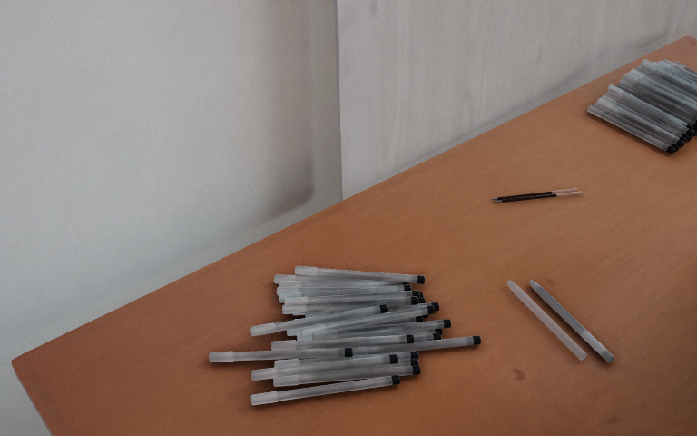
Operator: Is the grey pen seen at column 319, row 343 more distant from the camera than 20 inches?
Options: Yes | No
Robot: Yes
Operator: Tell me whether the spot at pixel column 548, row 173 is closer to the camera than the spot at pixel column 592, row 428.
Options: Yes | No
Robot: No
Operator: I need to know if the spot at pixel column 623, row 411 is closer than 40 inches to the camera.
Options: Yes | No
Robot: Yes
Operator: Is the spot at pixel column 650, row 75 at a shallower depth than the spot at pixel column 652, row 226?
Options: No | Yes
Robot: No
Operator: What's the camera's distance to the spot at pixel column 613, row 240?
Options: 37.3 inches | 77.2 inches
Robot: 37.3 inches
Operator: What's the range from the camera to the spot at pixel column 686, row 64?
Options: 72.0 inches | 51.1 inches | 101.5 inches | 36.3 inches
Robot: 51.1 inches
